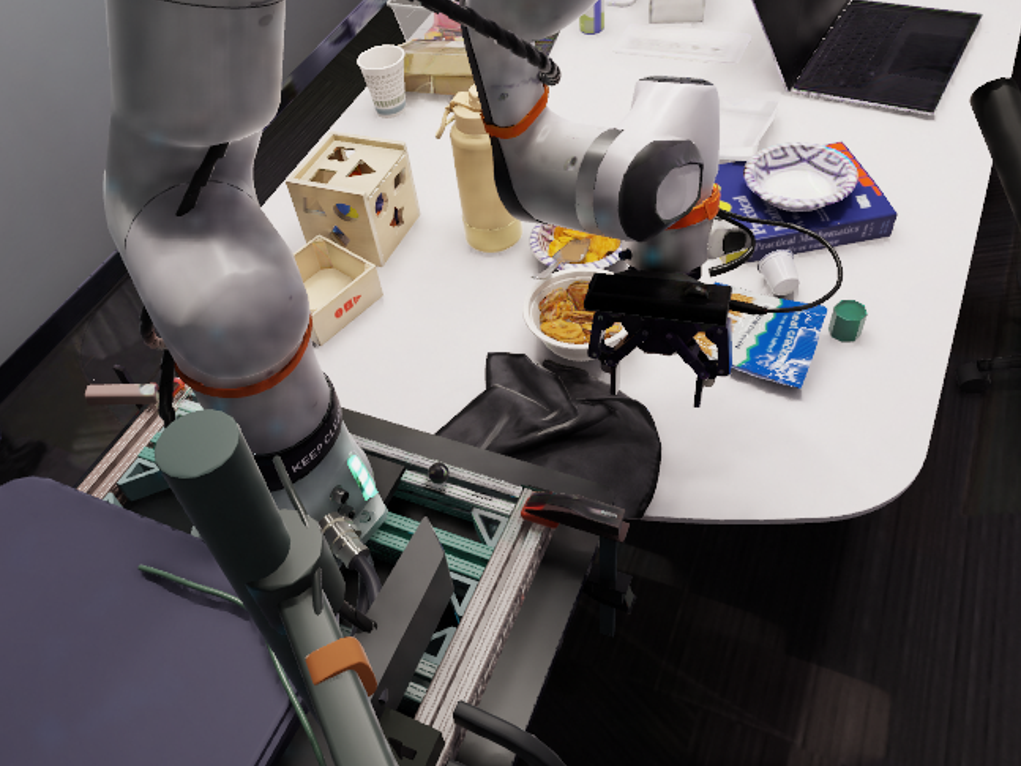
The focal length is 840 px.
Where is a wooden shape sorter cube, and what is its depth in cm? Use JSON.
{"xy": [379, 242], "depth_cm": 129.5}
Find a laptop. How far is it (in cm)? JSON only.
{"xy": [886, 63], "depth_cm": 147.1}
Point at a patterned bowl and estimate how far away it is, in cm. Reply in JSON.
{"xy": [826, 182], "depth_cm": 122.9}
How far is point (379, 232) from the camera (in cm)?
128.8
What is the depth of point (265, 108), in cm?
55.1
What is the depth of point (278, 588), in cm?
37.2
